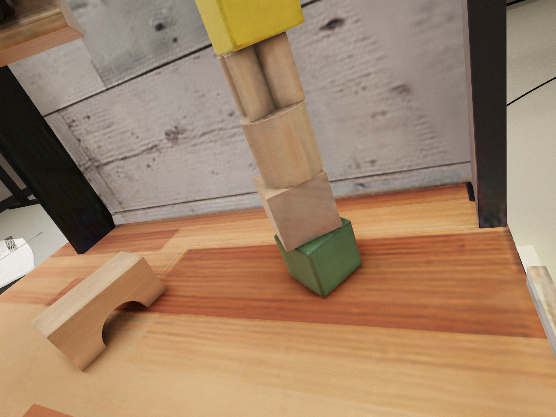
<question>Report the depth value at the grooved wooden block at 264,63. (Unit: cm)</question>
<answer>12.0 cm from the camera.</answer>
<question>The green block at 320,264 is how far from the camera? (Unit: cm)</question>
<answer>The camera is 14.8 cm from the green block at 320,264.</answer>
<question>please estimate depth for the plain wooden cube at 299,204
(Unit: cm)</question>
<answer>About 13.9 cm.</answer>
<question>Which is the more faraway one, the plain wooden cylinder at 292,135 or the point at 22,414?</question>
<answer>The point at 22,414 is more distant.</answer>
